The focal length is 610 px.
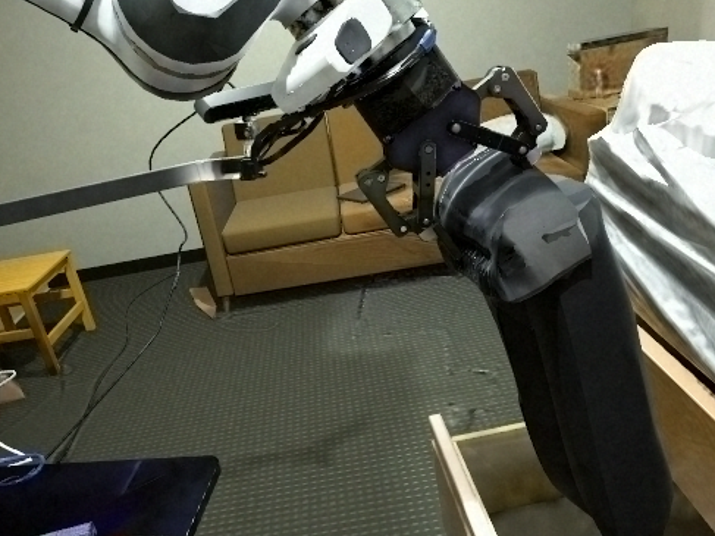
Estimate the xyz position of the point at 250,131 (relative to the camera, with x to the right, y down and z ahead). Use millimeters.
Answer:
(-168, -213, 939)

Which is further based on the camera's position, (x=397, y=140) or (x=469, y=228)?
(x=469, y=228)

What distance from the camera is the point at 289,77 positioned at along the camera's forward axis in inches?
15.21

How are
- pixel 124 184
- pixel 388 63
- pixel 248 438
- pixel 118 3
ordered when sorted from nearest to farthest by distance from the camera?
pixel 118 3
pixel 388 63
pixel 124 184
pixel 248 438

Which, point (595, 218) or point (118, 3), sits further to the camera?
point (595, 218)

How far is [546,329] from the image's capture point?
461mm

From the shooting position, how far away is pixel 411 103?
16.61 inches

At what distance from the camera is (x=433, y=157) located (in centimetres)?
45.5

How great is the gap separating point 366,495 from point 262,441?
473 millimetres

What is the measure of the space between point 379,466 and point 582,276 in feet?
5.155

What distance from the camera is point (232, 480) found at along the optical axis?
1913 mm

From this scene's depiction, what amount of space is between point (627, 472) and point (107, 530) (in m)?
0.608

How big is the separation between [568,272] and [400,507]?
144.7cm

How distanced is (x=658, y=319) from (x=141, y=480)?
2.205 ft

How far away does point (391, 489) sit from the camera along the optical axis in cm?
177.7

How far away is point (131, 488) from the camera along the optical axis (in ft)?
2.663

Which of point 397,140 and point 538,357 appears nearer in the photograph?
point 397,140

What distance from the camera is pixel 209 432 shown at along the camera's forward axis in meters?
2.170

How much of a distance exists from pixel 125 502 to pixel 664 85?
0.789m

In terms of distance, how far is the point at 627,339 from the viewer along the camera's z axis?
0.453 m

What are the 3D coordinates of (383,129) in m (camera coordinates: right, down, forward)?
(0.019, -0.101, 0.442)

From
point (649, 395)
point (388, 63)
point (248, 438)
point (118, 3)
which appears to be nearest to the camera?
point (118, 3)

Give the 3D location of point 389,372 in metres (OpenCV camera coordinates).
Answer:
(0.123, 0.403, 2.355)
